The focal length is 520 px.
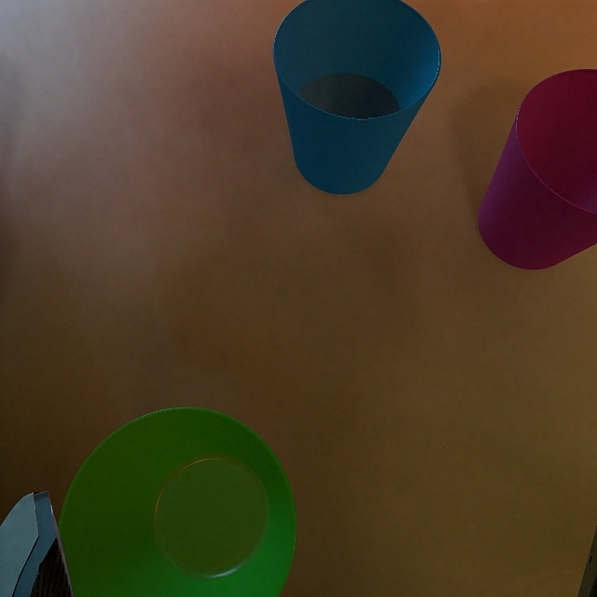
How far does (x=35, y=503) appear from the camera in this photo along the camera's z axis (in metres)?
0.096

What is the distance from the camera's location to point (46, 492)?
0.100 m

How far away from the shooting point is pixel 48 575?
88 millimetres

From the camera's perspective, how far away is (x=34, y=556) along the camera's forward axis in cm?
8.6

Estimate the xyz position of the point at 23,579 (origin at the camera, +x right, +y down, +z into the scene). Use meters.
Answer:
(-0.044, 0.045, 0.082)

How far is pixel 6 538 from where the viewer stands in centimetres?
8.8

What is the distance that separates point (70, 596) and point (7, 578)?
0.68 inches

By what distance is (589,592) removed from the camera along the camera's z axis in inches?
3.82

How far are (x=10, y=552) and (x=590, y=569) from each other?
0.354 feet

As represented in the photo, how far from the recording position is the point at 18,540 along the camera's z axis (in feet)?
0.288

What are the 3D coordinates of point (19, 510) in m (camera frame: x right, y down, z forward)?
(-0.051, 0.039, 0.094)

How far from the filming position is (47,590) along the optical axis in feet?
0.285

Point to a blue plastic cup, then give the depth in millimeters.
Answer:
(338,113), 287 millimeters
